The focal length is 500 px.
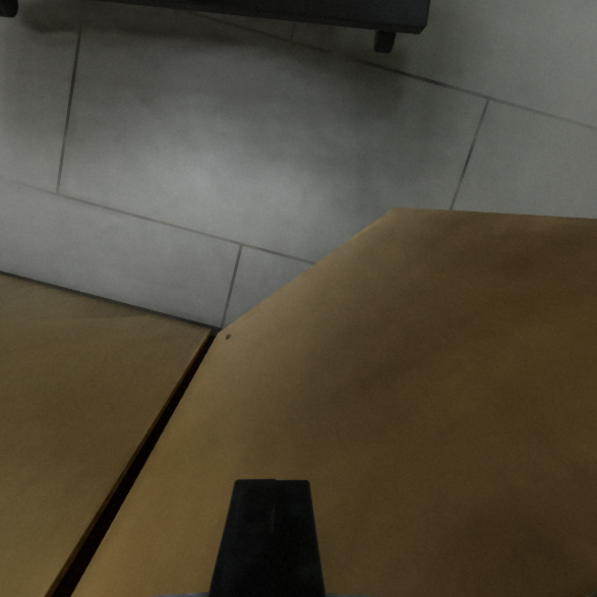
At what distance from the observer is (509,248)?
27.2 centimetres

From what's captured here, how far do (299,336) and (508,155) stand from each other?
570mm

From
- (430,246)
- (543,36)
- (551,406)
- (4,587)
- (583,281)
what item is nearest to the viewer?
(551,406)

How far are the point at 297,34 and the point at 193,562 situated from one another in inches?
29.69

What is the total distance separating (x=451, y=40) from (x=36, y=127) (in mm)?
635

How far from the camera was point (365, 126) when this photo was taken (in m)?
0.787

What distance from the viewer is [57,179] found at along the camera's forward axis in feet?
2.608

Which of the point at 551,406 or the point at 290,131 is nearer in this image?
the point at 551,406

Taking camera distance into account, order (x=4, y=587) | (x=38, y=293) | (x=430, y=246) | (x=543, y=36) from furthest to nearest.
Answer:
(x=543, y=36) → (x=38, y=293) → (x=430, y=246) → (x=4, y=587)

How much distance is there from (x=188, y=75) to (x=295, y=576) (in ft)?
2.686

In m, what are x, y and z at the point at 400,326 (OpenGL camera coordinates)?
(0.054, -0.016, -0.271)

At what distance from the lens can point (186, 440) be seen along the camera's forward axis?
0.337 meters

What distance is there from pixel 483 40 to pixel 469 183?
200 millimetres

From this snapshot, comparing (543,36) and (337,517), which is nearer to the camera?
(337,517)

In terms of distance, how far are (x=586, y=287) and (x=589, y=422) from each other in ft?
0.250

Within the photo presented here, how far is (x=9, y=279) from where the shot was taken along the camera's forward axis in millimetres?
689

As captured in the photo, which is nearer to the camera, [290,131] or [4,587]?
[4,587]

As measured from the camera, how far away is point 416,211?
552mm

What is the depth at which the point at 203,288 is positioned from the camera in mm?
831

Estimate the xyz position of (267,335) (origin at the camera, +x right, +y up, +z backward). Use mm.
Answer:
(-29, -35, -477)

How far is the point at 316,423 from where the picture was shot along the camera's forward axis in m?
0.228

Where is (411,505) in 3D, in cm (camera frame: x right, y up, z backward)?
(3.2, -5.8, -13.9)

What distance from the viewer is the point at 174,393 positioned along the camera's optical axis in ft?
1.628
